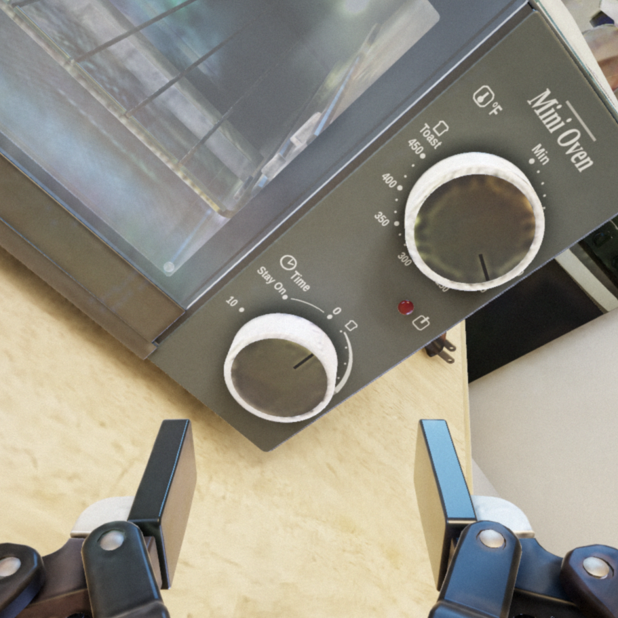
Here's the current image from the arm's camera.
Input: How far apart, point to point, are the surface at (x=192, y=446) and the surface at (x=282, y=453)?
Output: 15.8 cm
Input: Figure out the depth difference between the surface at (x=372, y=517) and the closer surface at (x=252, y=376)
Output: 10.8 cm
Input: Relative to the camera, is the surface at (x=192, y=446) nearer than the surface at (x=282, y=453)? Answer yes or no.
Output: yes
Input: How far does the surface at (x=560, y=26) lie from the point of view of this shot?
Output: 21.1 cm
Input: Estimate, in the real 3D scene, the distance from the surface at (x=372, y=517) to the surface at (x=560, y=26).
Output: 25.1 cm
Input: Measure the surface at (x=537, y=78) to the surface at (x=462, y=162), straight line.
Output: 3.3 cm
